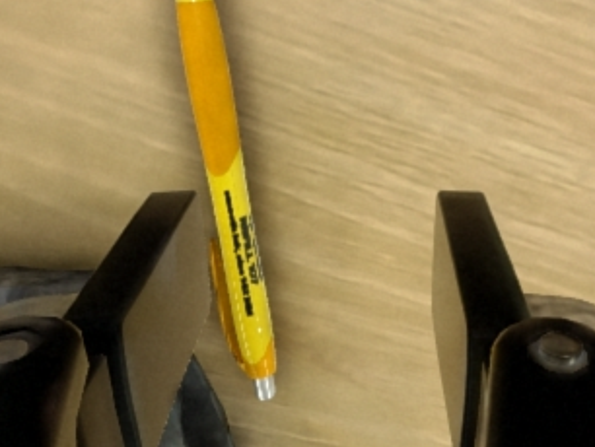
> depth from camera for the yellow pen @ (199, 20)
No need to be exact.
17 centimetres
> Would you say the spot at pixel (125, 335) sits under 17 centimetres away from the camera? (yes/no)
Yes
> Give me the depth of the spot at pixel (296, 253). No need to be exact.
21 centimetres
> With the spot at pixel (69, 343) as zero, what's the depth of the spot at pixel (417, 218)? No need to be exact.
13 centimetres
